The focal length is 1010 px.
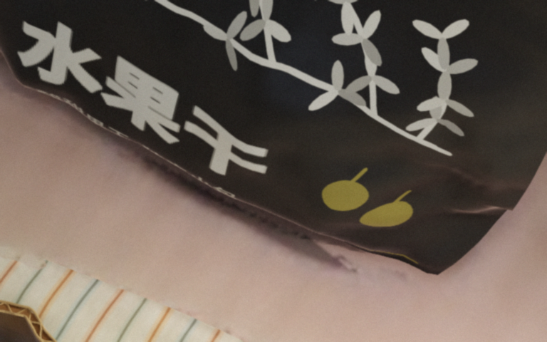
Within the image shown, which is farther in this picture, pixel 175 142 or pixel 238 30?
pixel 175 142

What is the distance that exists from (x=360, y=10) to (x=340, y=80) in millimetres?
25

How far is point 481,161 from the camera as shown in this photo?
0.303 meters

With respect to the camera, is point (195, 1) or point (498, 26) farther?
point (195, 1)

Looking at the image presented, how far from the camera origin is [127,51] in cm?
33.1

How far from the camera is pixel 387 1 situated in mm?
278

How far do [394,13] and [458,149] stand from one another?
4.9 centimetres

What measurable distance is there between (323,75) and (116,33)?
0.073m

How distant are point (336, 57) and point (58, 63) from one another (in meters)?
0.107

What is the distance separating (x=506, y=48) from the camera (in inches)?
10.62

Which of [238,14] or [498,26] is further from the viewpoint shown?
[238,14]

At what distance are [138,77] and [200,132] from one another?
0.027m

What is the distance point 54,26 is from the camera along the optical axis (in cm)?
33.9

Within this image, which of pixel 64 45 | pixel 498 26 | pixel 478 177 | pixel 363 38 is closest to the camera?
pixel 498 26

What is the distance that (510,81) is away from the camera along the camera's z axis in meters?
0.276

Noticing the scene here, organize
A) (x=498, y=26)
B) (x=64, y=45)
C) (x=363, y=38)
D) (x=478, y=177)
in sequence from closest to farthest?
(x=498, y=26)
(x=363, y=38)
(x=478, y=177)
(x=64, y=45)

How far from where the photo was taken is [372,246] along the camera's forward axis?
1.169 feet

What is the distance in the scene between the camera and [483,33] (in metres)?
0.270

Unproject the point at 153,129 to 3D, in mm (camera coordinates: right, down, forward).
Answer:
(-41, -14, 349)

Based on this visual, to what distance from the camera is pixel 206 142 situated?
0.340 metres

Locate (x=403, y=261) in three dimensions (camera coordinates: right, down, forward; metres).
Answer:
(0.047, 0.032, 0.366)

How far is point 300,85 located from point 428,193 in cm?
6.0

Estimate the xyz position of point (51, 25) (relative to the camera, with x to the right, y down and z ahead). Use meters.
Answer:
(-0.074, -0.049, 0.339)
